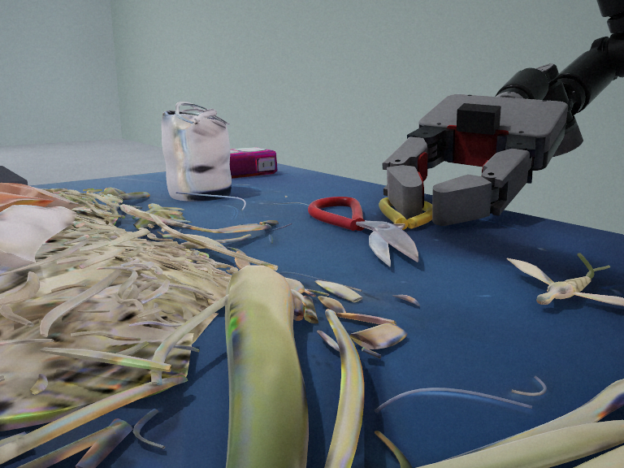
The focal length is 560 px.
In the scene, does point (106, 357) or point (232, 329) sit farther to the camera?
point (232, 329)

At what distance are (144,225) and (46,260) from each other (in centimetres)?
20.5

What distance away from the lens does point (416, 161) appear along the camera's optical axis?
56.4 centimetres

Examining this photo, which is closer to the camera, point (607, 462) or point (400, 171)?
point (607, 462)

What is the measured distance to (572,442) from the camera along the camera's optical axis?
19.0 centimetres

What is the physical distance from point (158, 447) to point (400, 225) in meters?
0.331

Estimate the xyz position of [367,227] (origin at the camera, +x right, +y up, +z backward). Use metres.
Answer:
(0.048, 0.006, -0.483)

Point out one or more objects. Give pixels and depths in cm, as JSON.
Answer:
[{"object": "green stalk", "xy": [255, 426], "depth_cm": 18.2}, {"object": "long thin husk", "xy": [347, 448], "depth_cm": 17.4}, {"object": "scissors", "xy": [383, 233], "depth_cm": 45.5}]

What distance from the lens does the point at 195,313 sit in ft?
1.011

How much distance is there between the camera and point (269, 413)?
18.8cm

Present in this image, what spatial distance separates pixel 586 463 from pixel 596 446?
0.057 feet

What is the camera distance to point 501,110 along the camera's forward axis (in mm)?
641

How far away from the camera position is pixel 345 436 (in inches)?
7.08

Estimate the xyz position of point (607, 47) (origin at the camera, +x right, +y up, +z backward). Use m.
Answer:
(0.483, 0.305, -0.911)

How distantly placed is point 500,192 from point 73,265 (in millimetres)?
378

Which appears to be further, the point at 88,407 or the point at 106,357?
the point at 106,357

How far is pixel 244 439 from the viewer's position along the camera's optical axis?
17.8cm

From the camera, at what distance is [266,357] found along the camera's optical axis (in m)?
0.219
